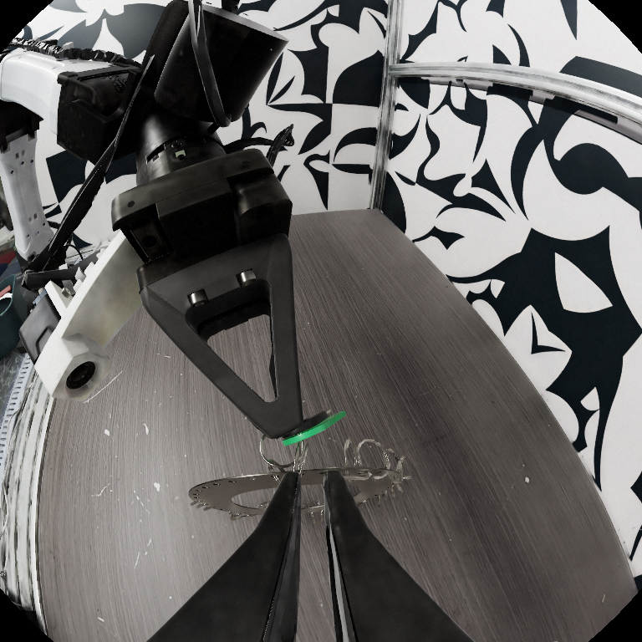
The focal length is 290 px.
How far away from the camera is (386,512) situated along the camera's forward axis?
0.781ft

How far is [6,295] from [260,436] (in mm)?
681

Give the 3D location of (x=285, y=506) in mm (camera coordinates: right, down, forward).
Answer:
(-10, 52, 69)

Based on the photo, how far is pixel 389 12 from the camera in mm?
396

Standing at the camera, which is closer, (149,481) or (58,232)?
(58,232)

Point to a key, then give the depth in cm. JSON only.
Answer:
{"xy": [317, 422], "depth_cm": 11.8}

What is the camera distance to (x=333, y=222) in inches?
26.38

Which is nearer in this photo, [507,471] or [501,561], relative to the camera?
[501,561]

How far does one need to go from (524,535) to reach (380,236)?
0.615 meters

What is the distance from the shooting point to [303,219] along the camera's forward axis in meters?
0.681

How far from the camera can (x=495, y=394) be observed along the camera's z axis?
1.110ft

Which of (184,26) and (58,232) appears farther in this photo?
(58,232)

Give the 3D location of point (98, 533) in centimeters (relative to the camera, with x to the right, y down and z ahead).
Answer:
(-24.1, 23.0, 18.2)

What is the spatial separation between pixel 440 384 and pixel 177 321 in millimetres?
337

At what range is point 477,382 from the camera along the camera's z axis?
35.3 cm

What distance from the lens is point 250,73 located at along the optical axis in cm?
10.3

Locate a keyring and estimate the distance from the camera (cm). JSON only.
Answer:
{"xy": [384, 483], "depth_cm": 16.2}

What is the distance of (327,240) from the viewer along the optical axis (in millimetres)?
606

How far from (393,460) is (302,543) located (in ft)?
0.427
